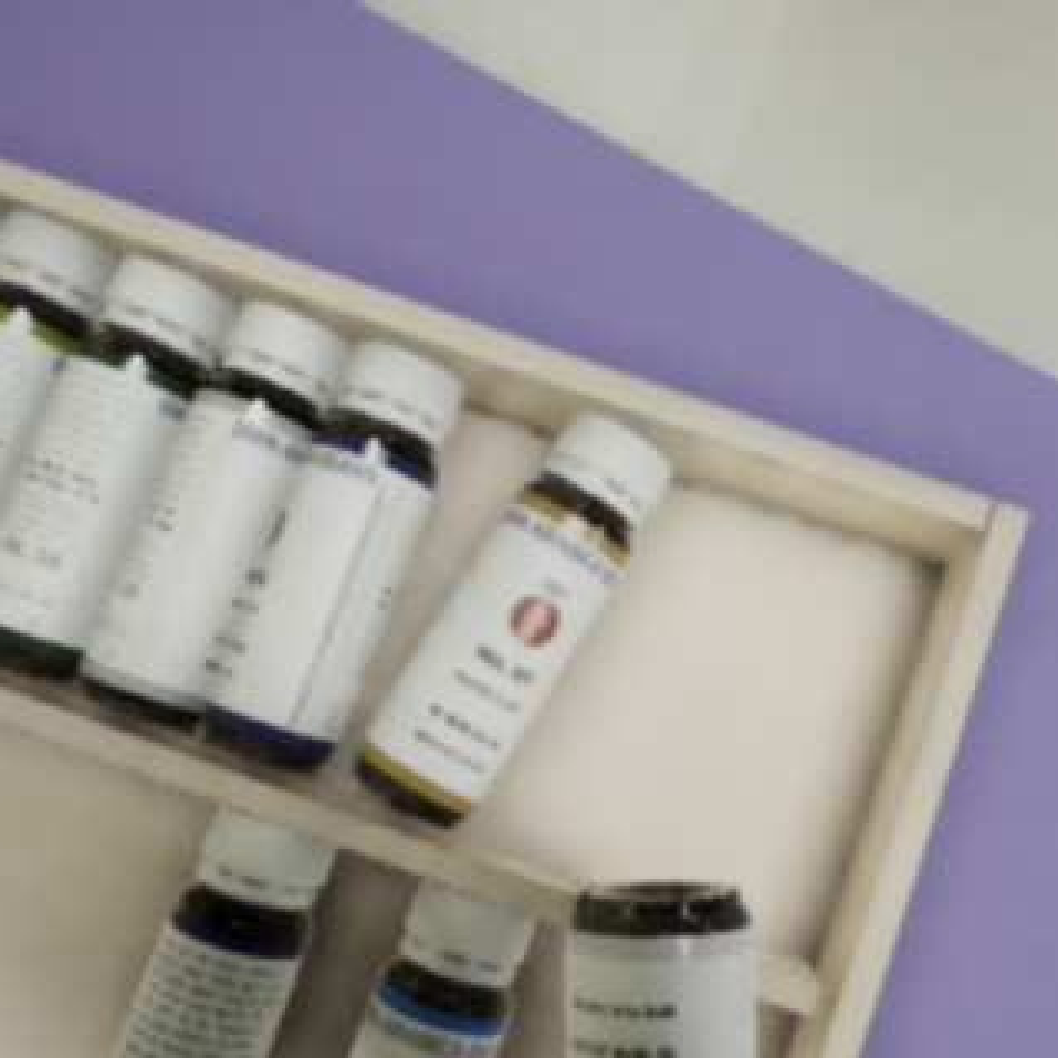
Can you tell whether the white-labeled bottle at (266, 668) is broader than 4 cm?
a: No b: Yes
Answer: a: No
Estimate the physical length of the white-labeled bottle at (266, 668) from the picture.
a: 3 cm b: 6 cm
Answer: b: 6 cm
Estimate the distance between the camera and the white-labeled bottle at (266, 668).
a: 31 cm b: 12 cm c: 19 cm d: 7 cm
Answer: c: 19 cm
